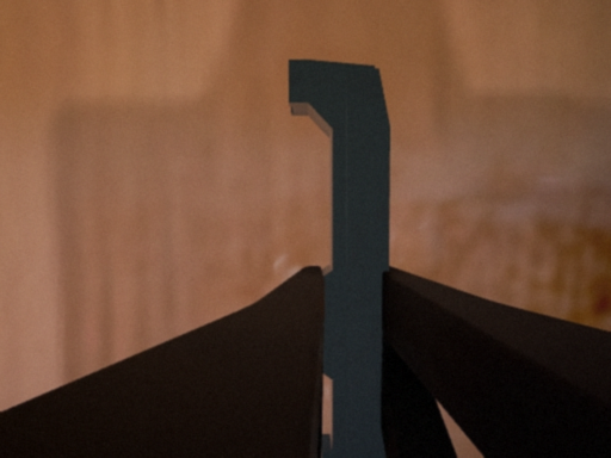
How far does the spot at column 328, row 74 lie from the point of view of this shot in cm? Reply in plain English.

Estimated at 7.2 cm.

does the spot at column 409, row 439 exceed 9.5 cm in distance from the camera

No.

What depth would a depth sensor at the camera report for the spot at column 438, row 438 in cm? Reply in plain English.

Maybe 6.2 cm.

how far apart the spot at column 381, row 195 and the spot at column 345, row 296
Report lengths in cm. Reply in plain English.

About 1.7 cm apart.

